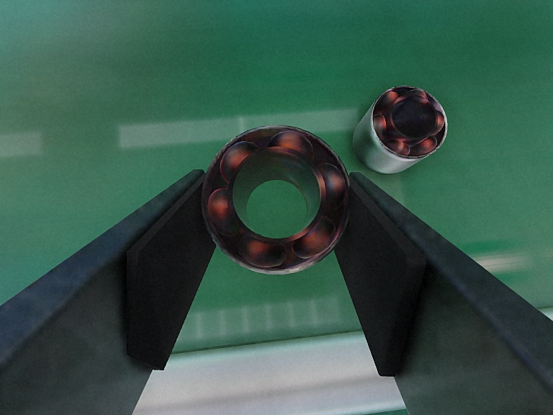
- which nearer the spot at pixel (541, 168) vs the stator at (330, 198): the stator at (330, 198)
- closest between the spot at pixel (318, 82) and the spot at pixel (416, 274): the spot at pixel (416, 274)
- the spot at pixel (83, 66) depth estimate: 18.5 centimetres
